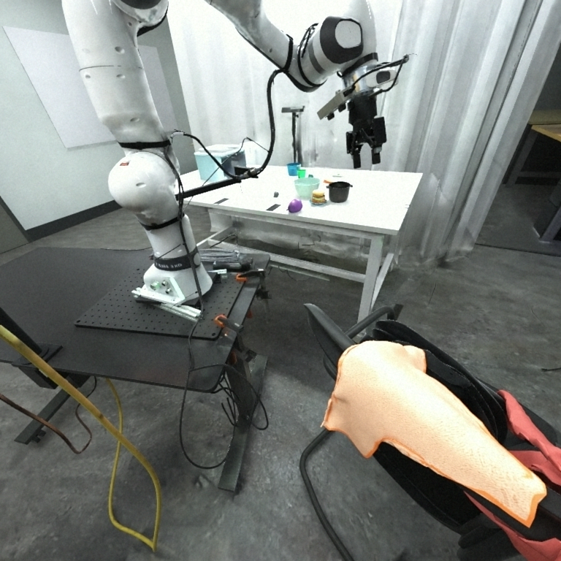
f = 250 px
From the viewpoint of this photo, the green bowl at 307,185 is 134.3 cm away.
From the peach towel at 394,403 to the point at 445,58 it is 211.7 cm.
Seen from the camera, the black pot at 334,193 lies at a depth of 127.3 cm.
